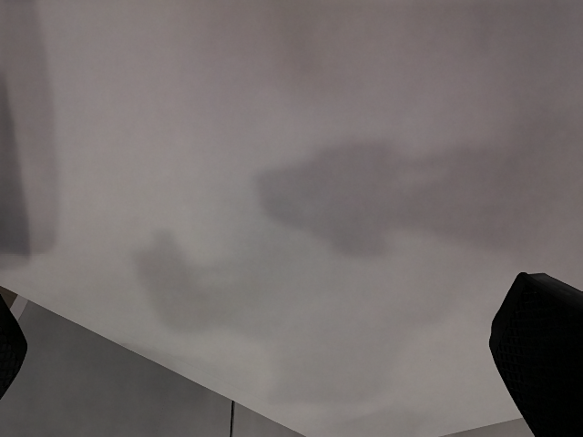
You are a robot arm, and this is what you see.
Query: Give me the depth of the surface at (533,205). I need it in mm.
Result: 165 mm
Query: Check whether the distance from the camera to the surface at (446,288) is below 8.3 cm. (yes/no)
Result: no
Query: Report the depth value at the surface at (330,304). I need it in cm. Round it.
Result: 21 cm
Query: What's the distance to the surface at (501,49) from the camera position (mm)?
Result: 118 mm
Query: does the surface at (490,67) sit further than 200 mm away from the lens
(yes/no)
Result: no
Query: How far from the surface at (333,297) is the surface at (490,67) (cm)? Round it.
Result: 13 cm
